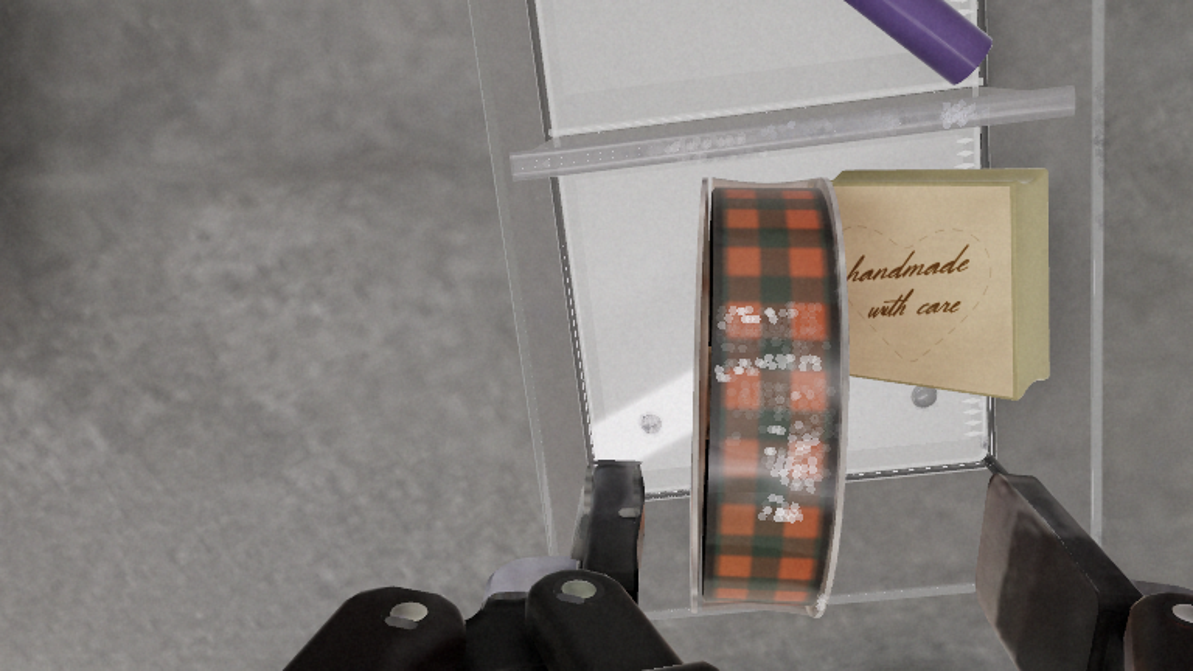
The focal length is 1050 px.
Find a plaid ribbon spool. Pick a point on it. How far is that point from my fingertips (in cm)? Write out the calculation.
Where the fingertips would meet: at (806, 520), depth ≈ 16.8 cm
Plaid ribbon spool: at (755, 238), depth ≈ 20.5 cm
Forward = object depth - fingertip depth = 20.5 - 16.8 = 3.7 cm
Right of the fingertips ≈ -0.3 cm
Down from the fingertips ≈ -4.9 cm
Straight-line distance = √(forward² + right² + down²) = √(3.7² + (-0.3)² + (-4.9)²) = 6.1 cm
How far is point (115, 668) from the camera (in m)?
0.329
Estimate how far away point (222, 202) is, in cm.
28.7
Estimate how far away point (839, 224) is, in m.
0.205
